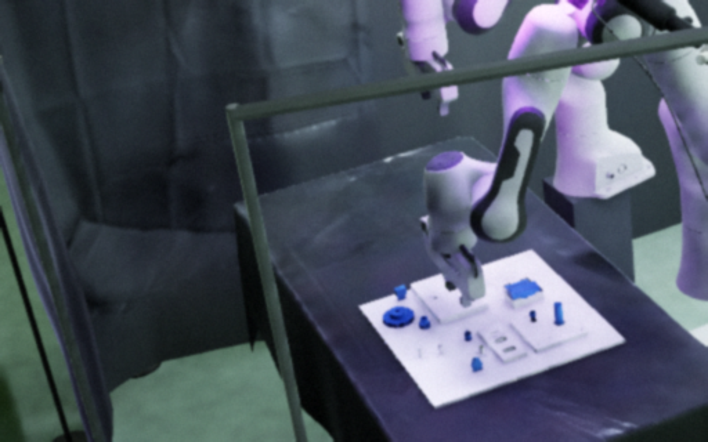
Q: pixel (620,267) vs the large blue gear @ (392,319), which is further away
A: pixel (620,267)
Q: Report the depth value at pixel (296,415). Give it in feet. A rough figure will do.
A: 6
Q: How far away from the viewer does pixel (481,71) sit? Give it in feet. A rough figure will do.
A: 5
Q: Report the depth value at pixel (686,32). Give it in feet. A rough figure will do.
A: 5
Q: How far is pixel (65,420) from where the picture was taken? Give it in feet. A rough figure will do.
A: 13
Q: What is the Euclidean distance between the large blue gear @ (392,319) and pixel (296,415)? Give it in feet. A rough figure will do.
A: 3
Q: Estimate depth: pixel (378,406). Give it in feet. A rough figure will do.
A: 8
